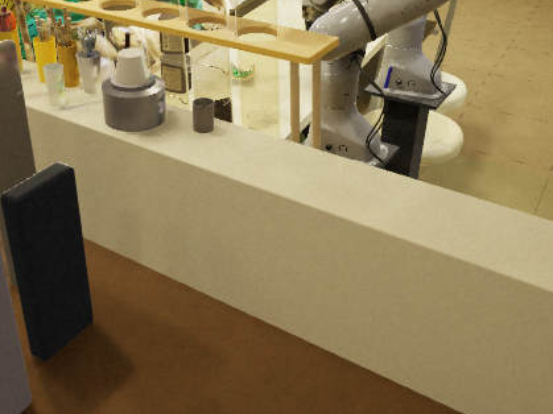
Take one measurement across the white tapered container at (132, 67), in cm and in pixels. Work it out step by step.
True size ≈ 8.7 cm
Endpoints: (132, 47), (132, 85)
Size in pixels = 85 - 47 = 38 px
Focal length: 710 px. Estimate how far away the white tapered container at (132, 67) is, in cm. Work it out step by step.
Depth = focal length × true size / size in pixels = 710 × 8.7 / 38 = 162.6 cm
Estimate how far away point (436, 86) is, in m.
2.163
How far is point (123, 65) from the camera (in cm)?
152.2
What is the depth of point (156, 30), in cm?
166.2
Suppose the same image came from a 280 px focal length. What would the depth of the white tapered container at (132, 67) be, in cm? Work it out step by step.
Depth = focal length × true size / size in pixels = 280 × 8.7 / 38 = 64.1 cm
